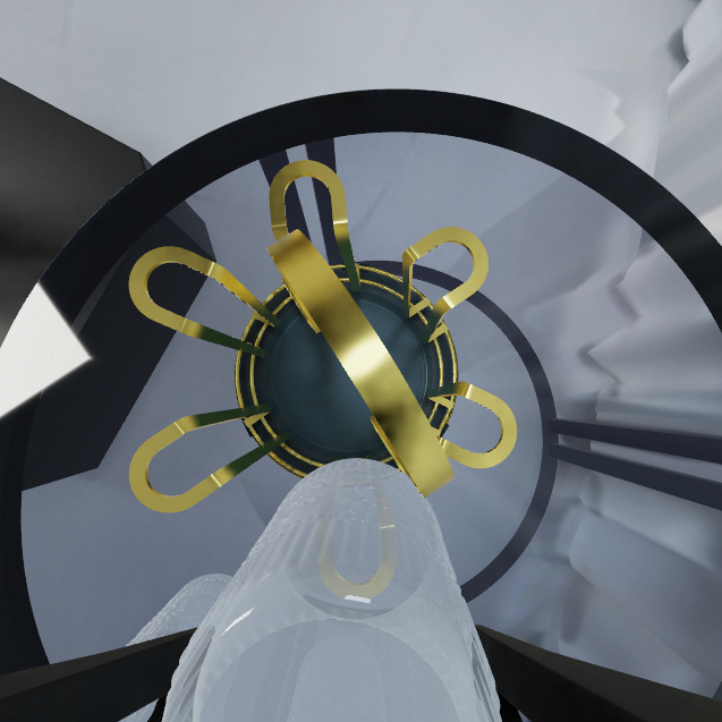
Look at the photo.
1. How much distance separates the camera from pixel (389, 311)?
Roughly 30.2 cm
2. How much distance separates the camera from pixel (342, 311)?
Roughly 8.9 cm
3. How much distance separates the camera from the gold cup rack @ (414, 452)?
Roughly 9.1 cm
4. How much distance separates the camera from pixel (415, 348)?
Roughly 29.9 cm
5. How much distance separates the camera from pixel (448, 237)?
Roughly 14.6 cm
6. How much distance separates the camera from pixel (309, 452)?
Roughly 28.5 cm
